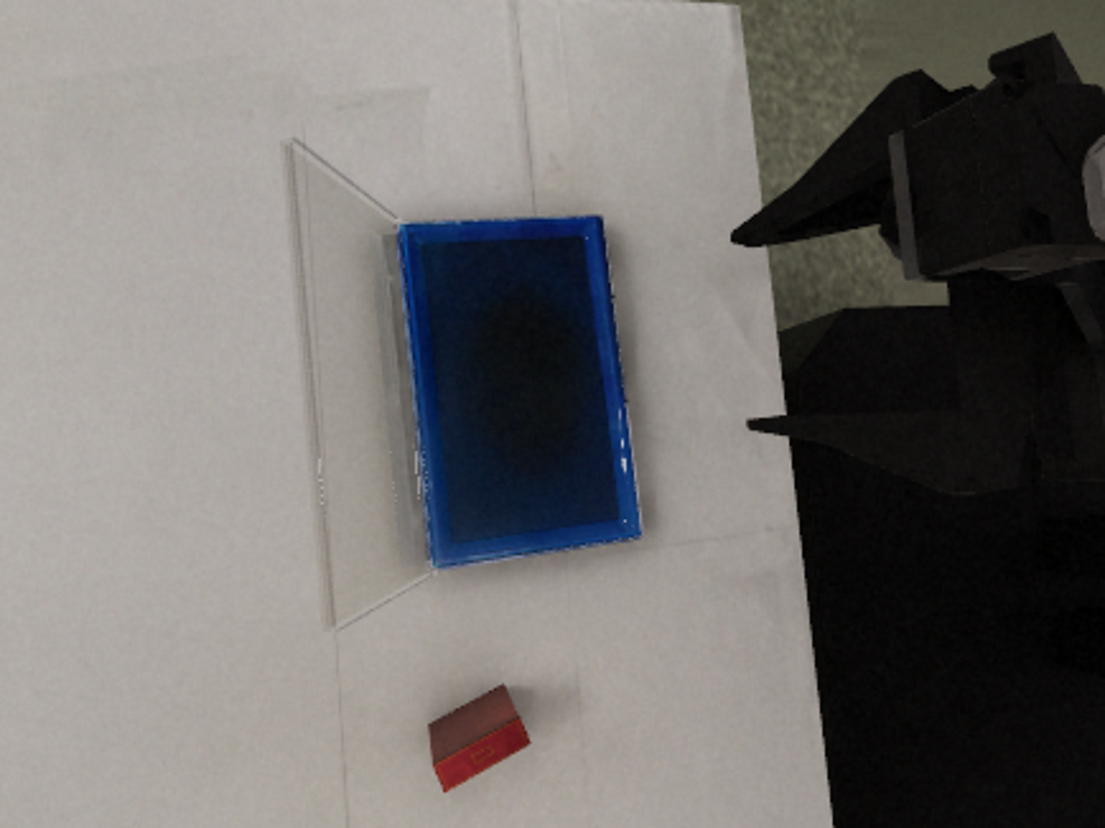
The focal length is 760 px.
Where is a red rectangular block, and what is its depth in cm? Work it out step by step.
Position in the image: (454, 750)
Opposite edges: (432, 760), (519, 713)
Apparent span = √((519 − 432)² + (760 − 713)²) = 99 px
Real span ≈ 3.2 cm
Depth = focal length × real span / apparent span = 760 × 3.2 / 99 = 24.6 cm
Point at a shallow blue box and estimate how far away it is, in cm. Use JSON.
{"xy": [477, 431], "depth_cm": 29.4}
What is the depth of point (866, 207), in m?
0.242
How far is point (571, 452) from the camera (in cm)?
30.3
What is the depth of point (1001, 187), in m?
0.109
